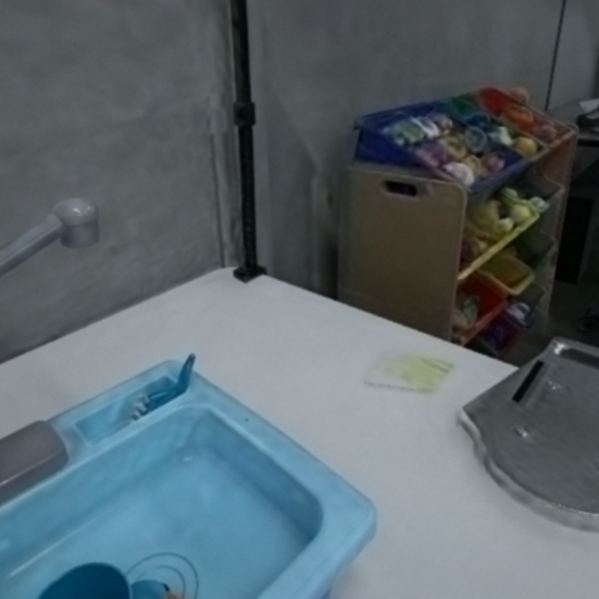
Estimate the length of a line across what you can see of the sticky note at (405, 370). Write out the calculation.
Real span ≈ 8.4 cm
Edge pixels: (375, 366), (443, 376)
Span in pixels = √((443 - 375)² + (376 - 366)²) = 69 px
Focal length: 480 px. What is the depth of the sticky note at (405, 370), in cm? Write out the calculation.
Depth = focal length × real span / span in pixels = 480 × 8.4 / 69 = 58.4 cm
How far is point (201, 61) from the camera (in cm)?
80.6
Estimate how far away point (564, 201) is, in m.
1.620
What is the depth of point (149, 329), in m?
0.741
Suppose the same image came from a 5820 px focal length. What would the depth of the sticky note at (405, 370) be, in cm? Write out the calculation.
Depth = focal length × real span / span in pixels = 5820 × 8.4 / 69 = 708.5 cm
